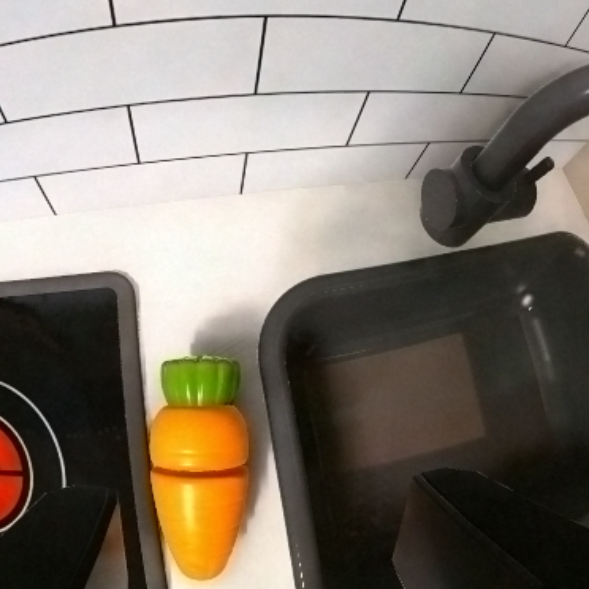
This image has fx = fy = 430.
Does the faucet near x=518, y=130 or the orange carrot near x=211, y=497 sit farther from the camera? the faucet
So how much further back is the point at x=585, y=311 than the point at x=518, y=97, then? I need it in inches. 2.9 inches
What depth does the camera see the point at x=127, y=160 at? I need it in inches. 6.7 inches
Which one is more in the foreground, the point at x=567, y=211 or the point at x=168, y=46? the point at x=168, y=46
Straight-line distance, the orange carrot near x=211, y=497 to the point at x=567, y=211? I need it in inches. 11.2 inches
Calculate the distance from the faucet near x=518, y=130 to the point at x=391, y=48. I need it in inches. 2.5 inches
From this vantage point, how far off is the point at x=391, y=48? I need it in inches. 5.6 inches
